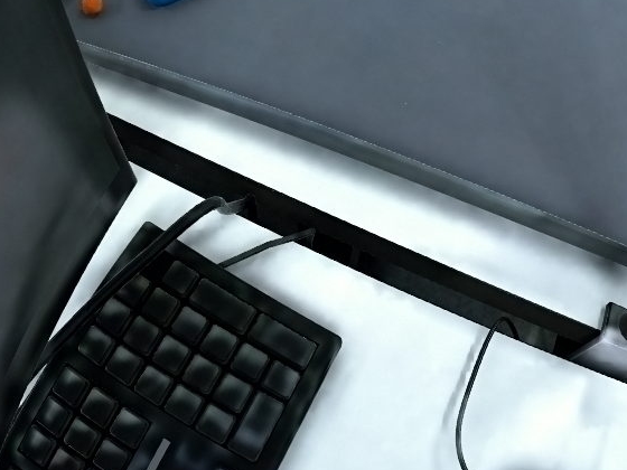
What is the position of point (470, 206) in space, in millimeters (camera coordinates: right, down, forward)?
(105, -19, 327)

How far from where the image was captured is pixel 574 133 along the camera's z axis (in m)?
0.36

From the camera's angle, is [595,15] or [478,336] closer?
[478,336]

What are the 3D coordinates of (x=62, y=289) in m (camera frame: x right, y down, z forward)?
(-0.105, 0.023, 0.194)

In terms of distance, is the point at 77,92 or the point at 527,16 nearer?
the point at 77,92

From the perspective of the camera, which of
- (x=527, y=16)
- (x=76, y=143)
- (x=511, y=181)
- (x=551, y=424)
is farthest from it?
(x=527, y=16)

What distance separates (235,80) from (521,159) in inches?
8.76

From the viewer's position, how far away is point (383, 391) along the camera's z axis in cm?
27.9

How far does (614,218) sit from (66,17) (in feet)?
1.16

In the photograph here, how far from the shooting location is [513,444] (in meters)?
0.26

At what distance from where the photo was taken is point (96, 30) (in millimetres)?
401

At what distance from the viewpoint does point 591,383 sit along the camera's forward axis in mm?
277

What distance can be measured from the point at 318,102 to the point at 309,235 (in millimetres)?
104

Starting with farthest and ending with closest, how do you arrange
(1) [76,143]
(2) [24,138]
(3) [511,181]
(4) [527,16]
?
(4) [527,16]
(3) [511,181]
(1) [76,143]
(2) [24,138]

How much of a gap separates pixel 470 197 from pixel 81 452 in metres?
0.28

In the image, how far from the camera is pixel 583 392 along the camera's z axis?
0.902 ft

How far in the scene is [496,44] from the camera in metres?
0.40

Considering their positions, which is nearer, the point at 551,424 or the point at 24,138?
the point at 24,138

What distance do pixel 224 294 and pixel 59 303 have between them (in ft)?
0.33

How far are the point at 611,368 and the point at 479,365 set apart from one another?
4.46 inches

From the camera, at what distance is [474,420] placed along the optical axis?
27.0 cm

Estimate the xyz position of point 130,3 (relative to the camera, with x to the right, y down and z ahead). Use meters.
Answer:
(-0.178, -0.207, 0.418)

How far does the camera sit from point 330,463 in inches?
10.23
